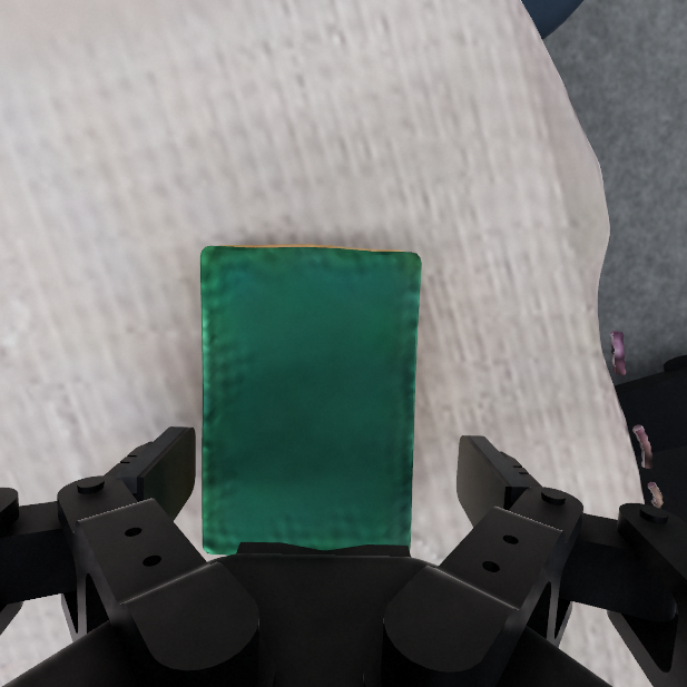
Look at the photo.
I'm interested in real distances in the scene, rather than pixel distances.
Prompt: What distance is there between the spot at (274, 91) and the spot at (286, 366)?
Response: Around 96 mm

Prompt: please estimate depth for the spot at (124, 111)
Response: Around 146 mm

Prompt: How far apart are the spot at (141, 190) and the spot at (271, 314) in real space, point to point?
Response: Around 70 mm

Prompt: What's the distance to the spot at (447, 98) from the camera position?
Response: Around 147 mm

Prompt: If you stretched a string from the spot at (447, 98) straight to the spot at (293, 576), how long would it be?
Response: Around 152 mm

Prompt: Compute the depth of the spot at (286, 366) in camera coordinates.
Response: Around 131 mm

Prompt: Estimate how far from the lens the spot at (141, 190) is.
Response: Around 150 mm

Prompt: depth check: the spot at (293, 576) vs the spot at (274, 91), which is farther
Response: The spot at (274, 91)

